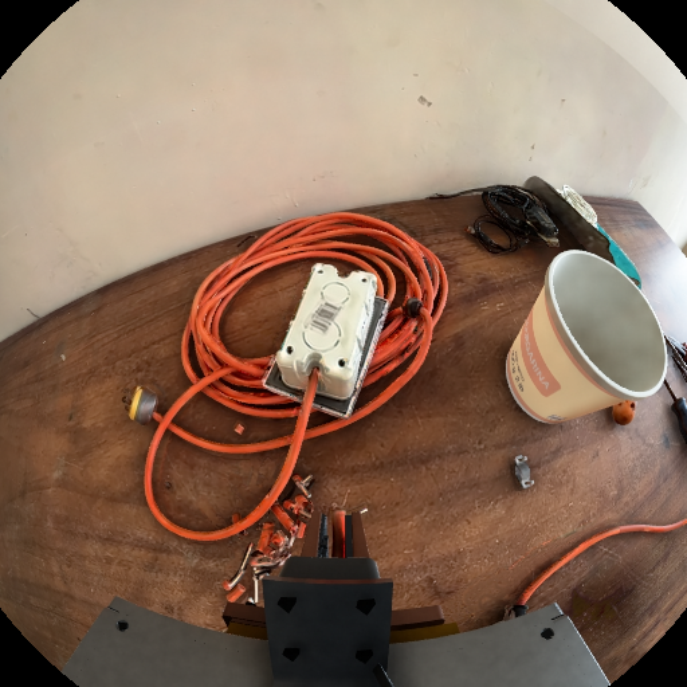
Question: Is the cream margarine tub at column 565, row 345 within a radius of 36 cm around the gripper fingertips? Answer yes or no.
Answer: yes

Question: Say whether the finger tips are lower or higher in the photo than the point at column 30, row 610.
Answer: higher

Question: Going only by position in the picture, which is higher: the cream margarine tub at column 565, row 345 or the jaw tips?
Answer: the cream margarine tub at column 565, row 345

